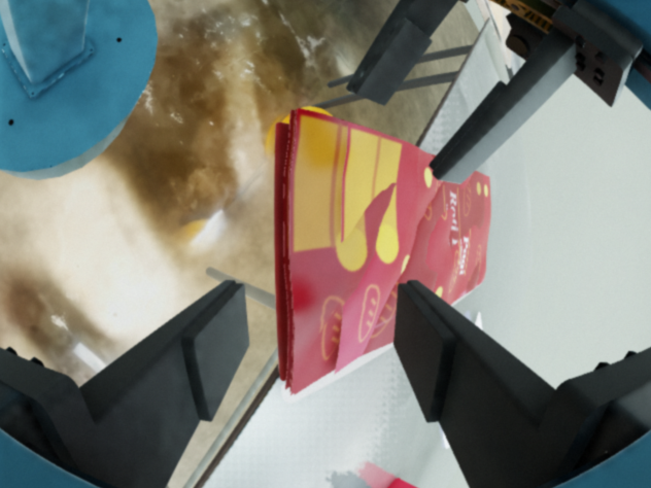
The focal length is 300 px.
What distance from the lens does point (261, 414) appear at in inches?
4.50

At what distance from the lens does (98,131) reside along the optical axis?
48.9cm

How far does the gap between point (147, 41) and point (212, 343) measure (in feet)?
2.587

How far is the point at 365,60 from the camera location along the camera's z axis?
0.112 meters

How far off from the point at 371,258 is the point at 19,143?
2.360ft

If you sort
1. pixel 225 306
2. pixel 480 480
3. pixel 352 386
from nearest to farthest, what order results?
pixel 480 480
pixel 225 306
pixel 352 386

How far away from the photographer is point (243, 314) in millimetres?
90

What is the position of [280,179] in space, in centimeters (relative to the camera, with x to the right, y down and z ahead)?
(-1.6, -2.4, 10.8)

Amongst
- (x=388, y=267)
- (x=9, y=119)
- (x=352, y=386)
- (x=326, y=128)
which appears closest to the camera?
(x=326, y=128)

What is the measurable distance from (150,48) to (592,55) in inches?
31.53

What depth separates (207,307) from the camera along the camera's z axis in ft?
0.228

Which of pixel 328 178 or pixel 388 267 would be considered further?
pixel 388 267

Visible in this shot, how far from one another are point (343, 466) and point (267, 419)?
98 mm

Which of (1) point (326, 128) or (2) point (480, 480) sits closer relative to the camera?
(2) point (480, 480)

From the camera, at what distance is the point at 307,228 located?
0.106m

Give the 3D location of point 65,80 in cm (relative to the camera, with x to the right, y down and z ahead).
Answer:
(-55.9, -35.1, 40.5)

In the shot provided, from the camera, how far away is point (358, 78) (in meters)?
0.116

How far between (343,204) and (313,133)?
0.101 ft

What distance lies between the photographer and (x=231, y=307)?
7.8 centimetres

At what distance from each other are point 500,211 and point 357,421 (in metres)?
0.326

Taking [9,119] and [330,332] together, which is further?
[9,119]

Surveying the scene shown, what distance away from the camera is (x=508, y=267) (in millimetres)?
447

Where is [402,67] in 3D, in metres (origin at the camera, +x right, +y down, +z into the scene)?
(0.035, -0.080, 0.117)
